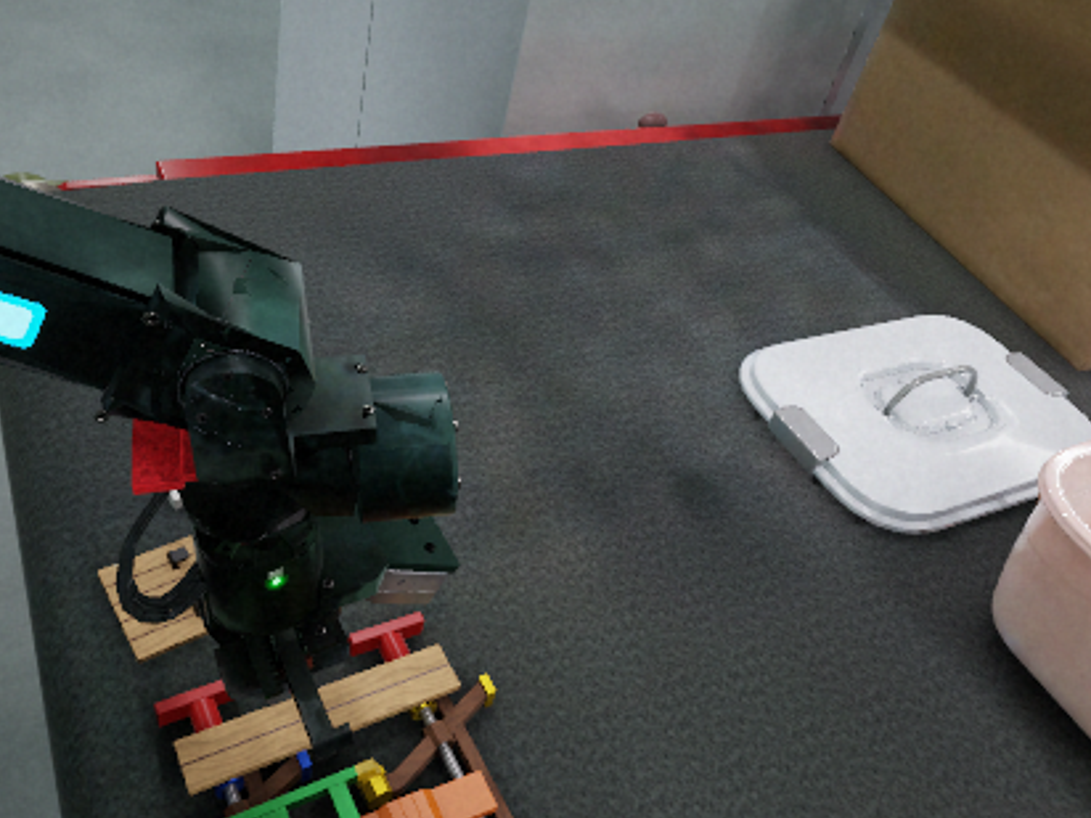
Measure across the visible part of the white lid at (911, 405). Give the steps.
True size ≈ 21.5 cm
Endpoints: (839, 333), (1011, 505)
Apparent size = √((1011 - 839)² + (505 - 333)²) = 243 px
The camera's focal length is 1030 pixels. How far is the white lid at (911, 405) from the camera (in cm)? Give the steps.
Distance = focal length × true size / apparent size = 1030 × 21.5 / 243 = 91.1 cm
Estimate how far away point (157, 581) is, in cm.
66.7
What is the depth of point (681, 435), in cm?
86.7
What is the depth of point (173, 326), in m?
0.357
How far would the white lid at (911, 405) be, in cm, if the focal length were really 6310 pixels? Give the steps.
Distance = focal length × true size / apparent size = 6310 × 21.5 / 243 = 558.3 cm
